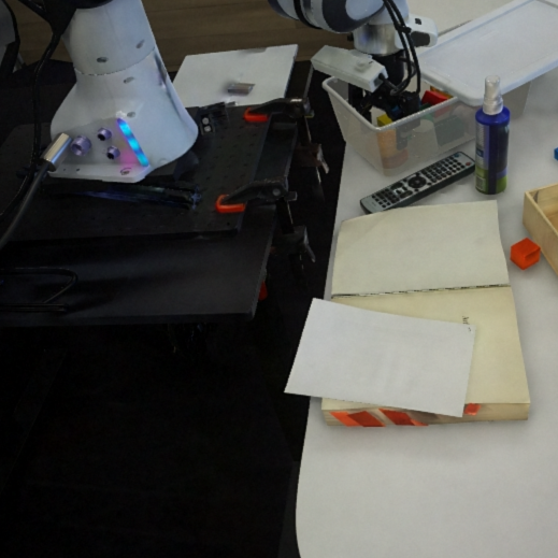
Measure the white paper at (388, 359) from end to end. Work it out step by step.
Real size ≈ 21.5 cm
Endpoints: (298, 345), (468, 373)
Size in the image = √((468 − 298)² + (373 − 345)²) = 172 px
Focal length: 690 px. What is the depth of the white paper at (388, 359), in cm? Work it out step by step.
Distance = focal length × real size / size in the image = 690 × 21.5 / 172 = 86.2 cm
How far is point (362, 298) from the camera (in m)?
0.940
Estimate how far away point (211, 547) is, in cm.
157.2
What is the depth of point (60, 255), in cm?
93.6
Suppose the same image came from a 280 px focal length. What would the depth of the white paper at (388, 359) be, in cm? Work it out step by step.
Distance = focal length × real size / size in the image = 280 × 21.5 / 172 = 35.0 cm
